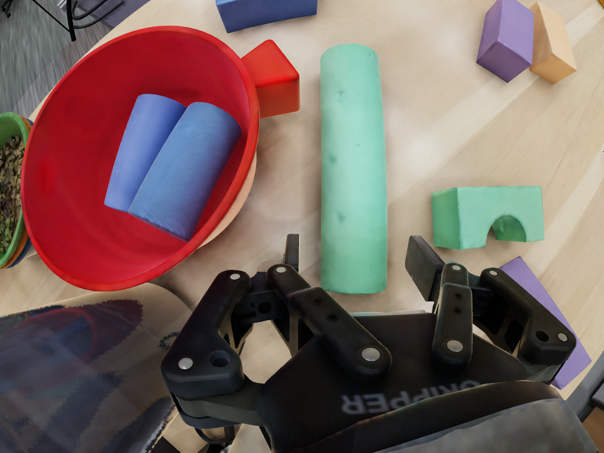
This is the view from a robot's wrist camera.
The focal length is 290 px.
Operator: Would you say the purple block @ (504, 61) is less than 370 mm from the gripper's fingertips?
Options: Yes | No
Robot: Yes
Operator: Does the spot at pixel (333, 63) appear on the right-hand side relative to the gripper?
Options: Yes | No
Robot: No
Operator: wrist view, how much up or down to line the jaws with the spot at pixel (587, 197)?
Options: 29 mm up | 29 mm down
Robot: 29 mm up
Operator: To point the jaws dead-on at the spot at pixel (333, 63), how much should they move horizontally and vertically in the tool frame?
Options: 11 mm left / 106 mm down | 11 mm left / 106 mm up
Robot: 11 mm left / 106 mm up
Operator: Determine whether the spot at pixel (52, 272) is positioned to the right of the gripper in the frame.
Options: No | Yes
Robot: No
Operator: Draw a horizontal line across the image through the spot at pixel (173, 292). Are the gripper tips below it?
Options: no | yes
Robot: no
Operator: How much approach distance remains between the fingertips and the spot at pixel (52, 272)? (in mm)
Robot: 7 mm
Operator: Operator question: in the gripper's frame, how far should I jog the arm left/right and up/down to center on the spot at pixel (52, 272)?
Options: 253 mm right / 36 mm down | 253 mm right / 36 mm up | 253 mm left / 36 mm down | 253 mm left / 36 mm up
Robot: 253 mm left / 36 mm down
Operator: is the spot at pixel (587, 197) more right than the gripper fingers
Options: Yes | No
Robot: Yes
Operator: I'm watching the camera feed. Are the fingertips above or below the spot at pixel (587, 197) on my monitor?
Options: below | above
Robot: below
